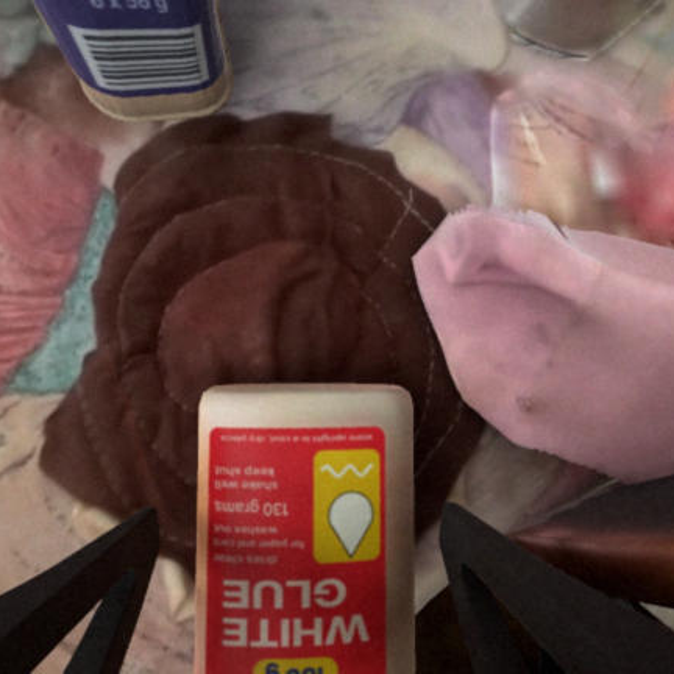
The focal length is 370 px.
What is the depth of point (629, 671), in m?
0.05
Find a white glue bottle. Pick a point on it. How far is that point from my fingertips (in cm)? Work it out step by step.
Where the fingertips would meet: at (300, 524), depth ≈ 10.4 cm
White glue bottle: at (347, 599), depth ≈ 9.6 cm
Ahead = object depth - fingertip depth = 9.6 - 10.4 = -0.8 cm
Right of the fingertips ≈ 1.3 cm
Down from the fingertips ≈ 1.6 cm
Straight-line distance = √(ahead² + right² + down²) = √((-0.8)² + 1.3² + 1.6²) = 2.2 cm
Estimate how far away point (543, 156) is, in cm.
17.0
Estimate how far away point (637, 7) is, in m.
0.18
